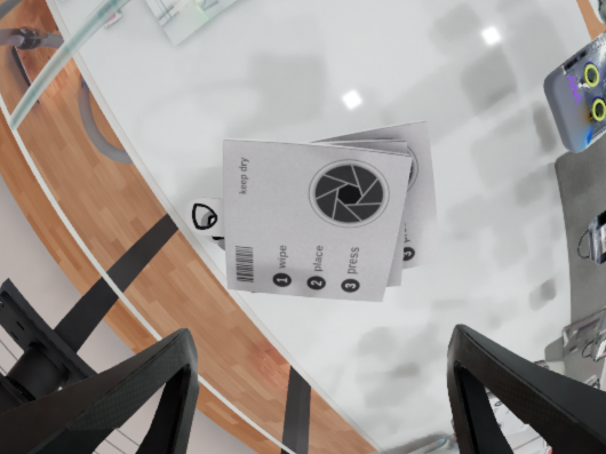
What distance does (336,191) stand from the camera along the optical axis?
160mm

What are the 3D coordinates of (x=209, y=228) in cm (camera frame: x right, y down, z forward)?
(-5.3, 0.1, 17.8)

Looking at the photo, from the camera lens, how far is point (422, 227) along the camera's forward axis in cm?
18.2

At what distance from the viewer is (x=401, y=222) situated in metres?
0.173

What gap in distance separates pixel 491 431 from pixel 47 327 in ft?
1.381

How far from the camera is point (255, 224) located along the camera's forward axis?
0.559 feet

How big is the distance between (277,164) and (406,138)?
0.070m

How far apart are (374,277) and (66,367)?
0.364m

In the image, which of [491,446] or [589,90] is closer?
[491,446]

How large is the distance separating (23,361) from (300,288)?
34.4cm

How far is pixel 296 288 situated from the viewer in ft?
0.610

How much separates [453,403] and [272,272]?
122 millimetres

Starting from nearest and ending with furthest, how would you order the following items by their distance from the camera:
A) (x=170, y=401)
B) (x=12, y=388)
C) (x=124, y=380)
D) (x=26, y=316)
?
(x=124, y=380) → (x=170, y=401) → (x=12, y=388) → (x=26, y=316)

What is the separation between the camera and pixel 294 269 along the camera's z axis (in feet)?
0.592

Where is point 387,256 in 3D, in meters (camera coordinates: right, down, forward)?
(0.047, 0.017, 0.174)

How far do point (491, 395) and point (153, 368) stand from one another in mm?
300

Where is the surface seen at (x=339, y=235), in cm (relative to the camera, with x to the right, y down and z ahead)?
(1.9, 0.4, 17.0)

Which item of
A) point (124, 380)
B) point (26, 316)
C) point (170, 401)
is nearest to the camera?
point (124, 380)

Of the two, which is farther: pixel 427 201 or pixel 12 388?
pixel 12 388

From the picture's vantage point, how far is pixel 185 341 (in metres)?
0.094

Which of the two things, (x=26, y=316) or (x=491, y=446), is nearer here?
(x=491, y=446)

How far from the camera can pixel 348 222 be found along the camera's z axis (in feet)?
0.547

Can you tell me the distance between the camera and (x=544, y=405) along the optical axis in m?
0.043
